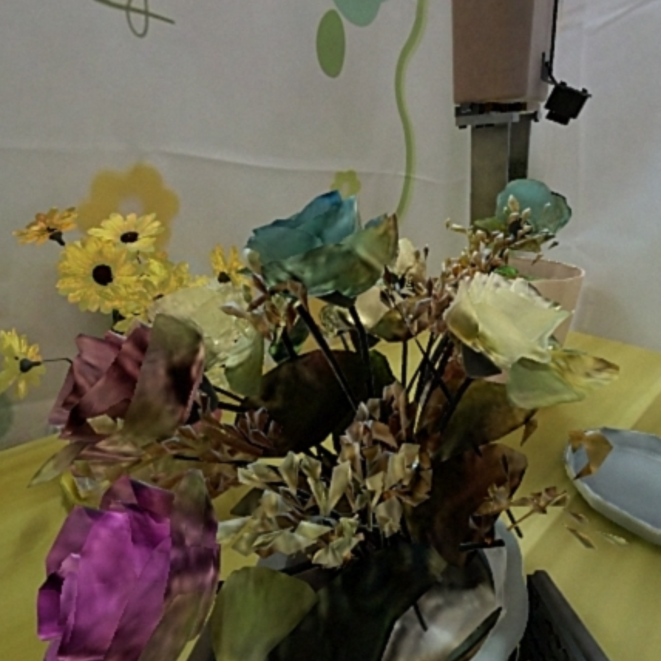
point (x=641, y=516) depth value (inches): 10
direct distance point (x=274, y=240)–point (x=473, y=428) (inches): 3
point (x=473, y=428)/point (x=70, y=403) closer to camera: point (x=70, y=403)
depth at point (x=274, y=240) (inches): 4
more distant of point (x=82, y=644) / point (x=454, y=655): point (x=454, y=655)
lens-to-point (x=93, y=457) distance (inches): 4
